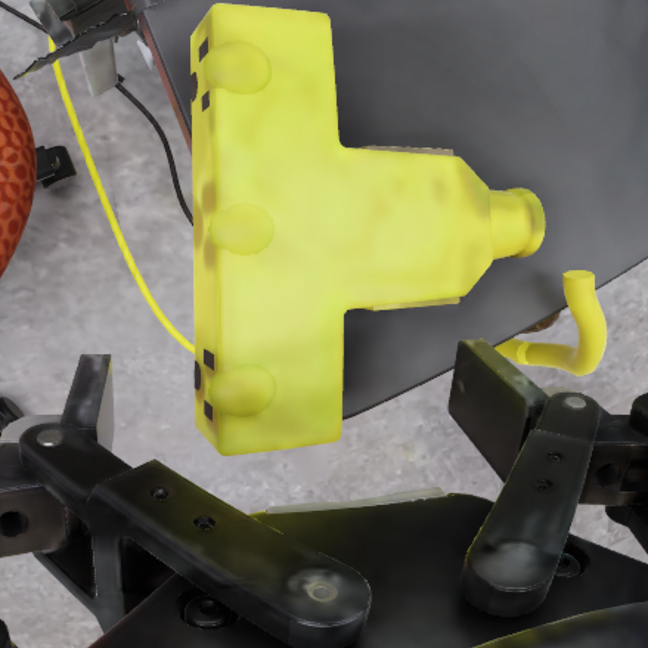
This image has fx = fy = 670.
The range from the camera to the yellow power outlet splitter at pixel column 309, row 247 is 6.2 inches.
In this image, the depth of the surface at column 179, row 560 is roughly 3.2 inches.
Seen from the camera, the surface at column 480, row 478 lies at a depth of 42.0 inches.
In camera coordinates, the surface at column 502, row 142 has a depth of 8.3 inches.
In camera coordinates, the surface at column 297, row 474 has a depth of 38.8 inches.
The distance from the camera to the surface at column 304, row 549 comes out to 3.2 inches.
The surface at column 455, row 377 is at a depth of 6.7 inches.
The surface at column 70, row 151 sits 34.4 inches from the camera.
